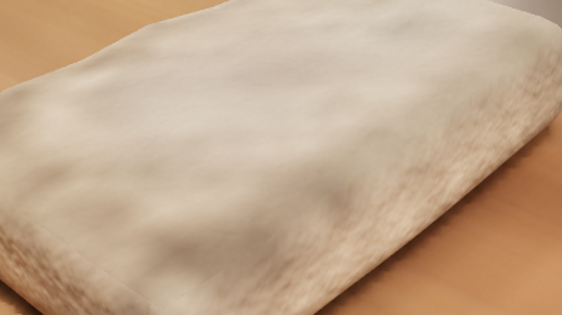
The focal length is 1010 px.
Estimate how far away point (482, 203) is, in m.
0.18
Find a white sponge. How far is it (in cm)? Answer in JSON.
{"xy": [203, 151], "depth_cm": 15.9}
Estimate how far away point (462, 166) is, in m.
0.17
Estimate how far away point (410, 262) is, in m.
0.17
